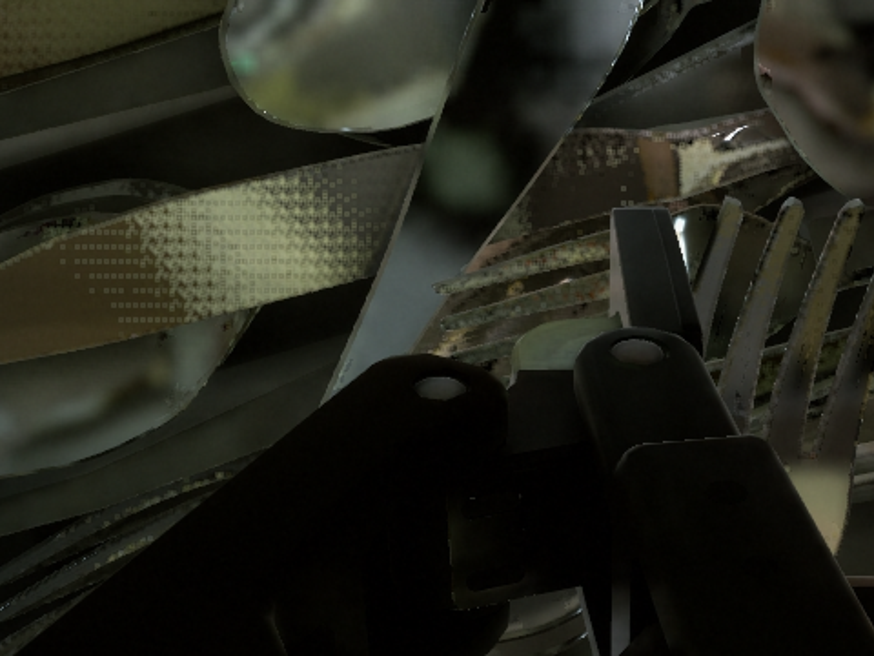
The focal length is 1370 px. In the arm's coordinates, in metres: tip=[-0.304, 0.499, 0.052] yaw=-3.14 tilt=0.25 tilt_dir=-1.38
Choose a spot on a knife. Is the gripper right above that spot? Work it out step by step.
Knife: at (199, 281)
Going straight down, the gripper lands at: (719, 202)
Offset right in the picture ≈ -0.086 m
Offset up in the picture ≈ -0.010 m
Picture right, in the arm's axes = (cos(yaw), sin(yaw)) = (cos(-3.14), sin(-3.14)) = (-1.000, -0.002)
Picture up, in the arm's axes = (-sin(yaw), cos(yaw)) = (0.002, -1.000)
Move = offset right × picture right + offset up × picture up = -0.086 × (-1.000, -0.002) + (-0.010) × (0.002, -1.000) = (0.086, 0.010) m
New position = tip + move = (-0.304, 0.499) + (0.086, 0.010) = (-0.218, 0.509) m
Length of the move = √(0.086² + 0.010²) = 0.087 m
Lined up (within 0.02 m)? 0.087 ≥ 0.02, so no
